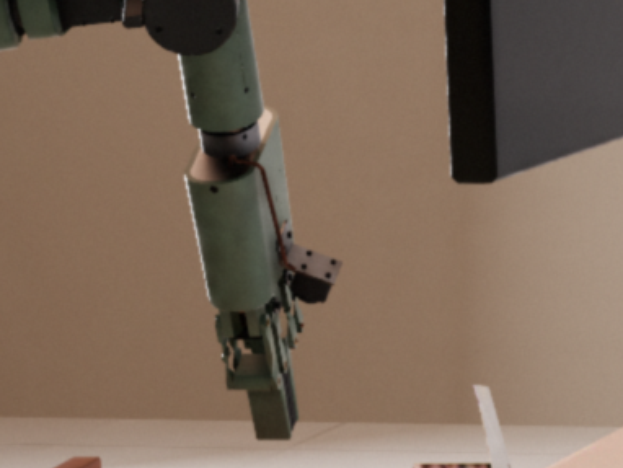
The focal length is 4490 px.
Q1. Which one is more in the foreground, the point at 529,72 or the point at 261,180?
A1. the point at 529,72

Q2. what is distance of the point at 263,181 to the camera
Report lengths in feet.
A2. 9.0 feet

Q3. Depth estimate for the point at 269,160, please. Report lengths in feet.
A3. 9.1 feet

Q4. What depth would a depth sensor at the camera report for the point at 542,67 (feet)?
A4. 7.3 feet

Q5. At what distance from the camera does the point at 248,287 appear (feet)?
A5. 9.1 feet

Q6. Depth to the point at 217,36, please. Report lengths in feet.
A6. 8.6 feet

